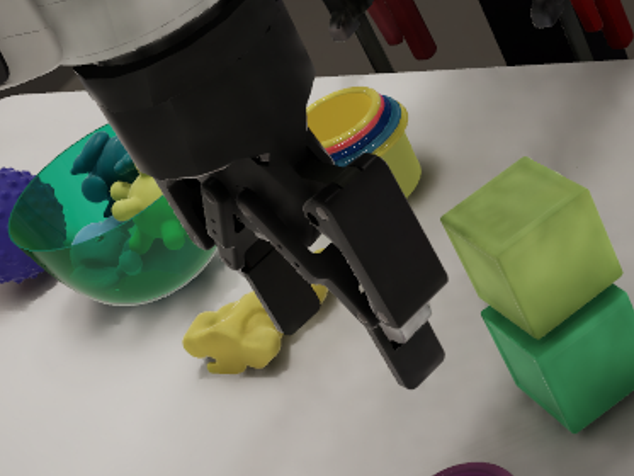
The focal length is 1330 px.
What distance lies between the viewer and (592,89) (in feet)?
2.85

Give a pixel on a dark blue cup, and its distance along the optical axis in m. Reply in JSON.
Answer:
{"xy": [386, 114], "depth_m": 0.844}

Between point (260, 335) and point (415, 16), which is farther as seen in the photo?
point (415, 16)

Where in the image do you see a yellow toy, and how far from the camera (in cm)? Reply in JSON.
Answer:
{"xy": [254, 330], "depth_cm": 78.4}

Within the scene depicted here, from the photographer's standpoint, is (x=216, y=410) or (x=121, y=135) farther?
(x=216, y=410)

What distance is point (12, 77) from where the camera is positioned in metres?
0.45

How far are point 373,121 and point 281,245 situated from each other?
14.24 inches

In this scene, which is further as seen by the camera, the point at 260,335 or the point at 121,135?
the point at 260,335

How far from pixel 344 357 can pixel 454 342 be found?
0.229 feet

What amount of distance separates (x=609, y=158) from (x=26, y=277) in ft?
1.44

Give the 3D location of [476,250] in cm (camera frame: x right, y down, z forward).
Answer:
(7.4, 0.6, 61.4)

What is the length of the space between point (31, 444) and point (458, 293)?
288 mm

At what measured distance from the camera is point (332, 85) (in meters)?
1.04

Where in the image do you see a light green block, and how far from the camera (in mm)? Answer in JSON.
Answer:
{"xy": [537, 221], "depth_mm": 596}

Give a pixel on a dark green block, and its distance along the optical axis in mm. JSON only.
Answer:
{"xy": [595, 342], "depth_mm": 622}

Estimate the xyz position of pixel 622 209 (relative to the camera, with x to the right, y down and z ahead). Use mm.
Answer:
(175, -16, 757)

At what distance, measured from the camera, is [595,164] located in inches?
31.63

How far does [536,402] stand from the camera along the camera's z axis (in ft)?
2.18

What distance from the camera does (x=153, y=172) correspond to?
0.47 meters

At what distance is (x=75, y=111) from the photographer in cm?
123.0

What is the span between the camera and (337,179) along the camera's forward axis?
44.6cm
